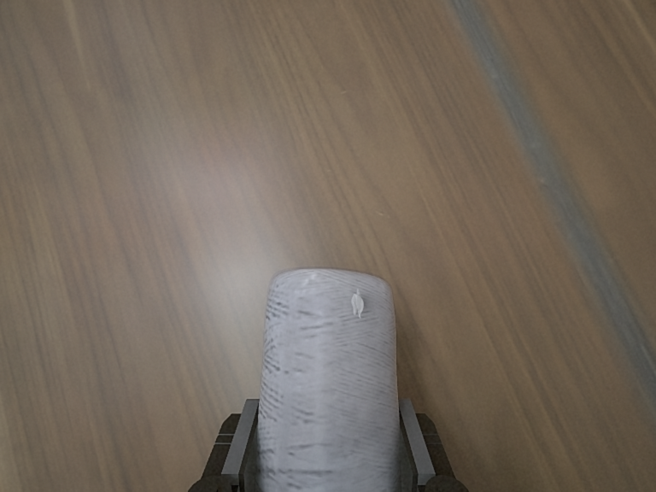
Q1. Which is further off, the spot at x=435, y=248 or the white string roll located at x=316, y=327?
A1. The spot at x=435, y=248.

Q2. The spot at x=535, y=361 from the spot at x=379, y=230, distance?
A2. 0.114 meters.

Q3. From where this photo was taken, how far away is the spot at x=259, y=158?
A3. 0.237 meters.

